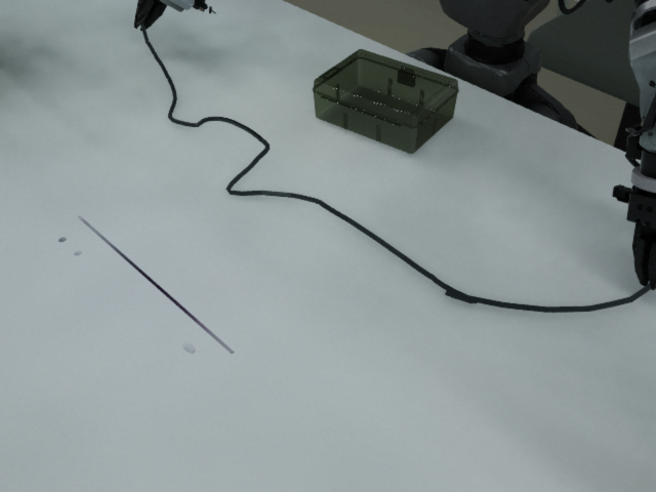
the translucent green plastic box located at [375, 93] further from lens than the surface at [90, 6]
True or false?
false
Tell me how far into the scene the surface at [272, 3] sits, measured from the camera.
130.0 centimeters
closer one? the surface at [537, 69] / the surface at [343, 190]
the surface at [343, 190]
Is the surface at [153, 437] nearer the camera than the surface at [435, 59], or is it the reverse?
the surface at [153, 437]
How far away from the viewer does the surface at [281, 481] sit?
60.7 centimeters
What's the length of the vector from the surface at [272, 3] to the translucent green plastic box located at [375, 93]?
45.1 centimeters
